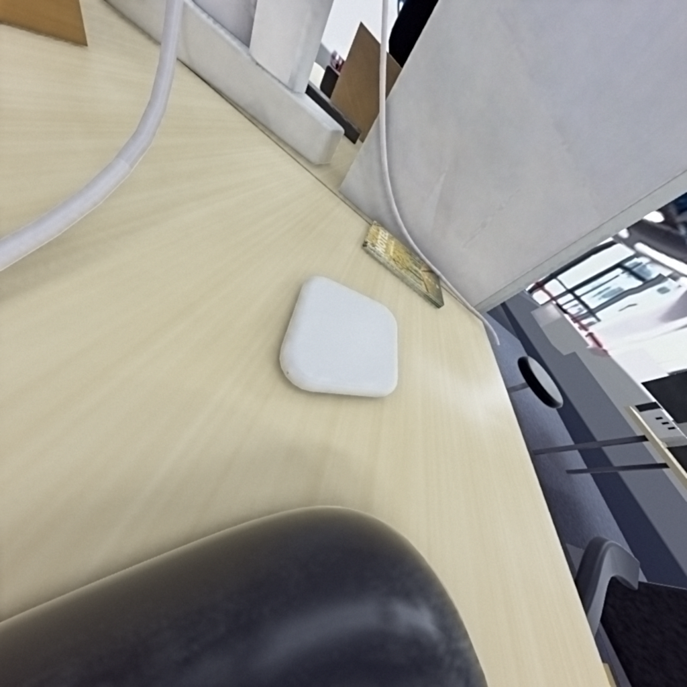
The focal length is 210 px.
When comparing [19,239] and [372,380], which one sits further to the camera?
[372,380]

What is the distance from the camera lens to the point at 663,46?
11.6cm

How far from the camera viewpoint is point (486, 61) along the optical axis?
0.430 feet

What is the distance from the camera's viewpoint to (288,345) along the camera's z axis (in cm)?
7.2

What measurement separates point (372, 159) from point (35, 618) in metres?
0.245

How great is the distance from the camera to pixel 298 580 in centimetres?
3.0

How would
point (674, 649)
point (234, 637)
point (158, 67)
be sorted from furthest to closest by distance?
1. point (674, 649)
2. point (158, 67)
3. point (234, 637)

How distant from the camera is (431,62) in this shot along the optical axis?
13.6cm

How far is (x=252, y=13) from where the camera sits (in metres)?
0.147

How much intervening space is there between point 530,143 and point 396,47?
0.380m

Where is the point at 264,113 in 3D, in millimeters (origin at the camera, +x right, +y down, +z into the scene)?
(-63, -184, 170)

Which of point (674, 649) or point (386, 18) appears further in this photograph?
point (674, 649)

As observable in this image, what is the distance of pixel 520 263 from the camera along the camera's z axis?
8.09 inches

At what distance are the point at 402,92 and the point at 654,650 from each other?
2.889 feet

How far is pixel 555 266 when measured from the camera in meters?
0.200

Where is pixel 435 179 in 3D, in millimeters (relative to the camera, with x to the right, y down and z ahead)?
(76, -135, 175)

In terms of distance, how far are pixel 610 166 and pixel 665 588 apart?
0.713 meters
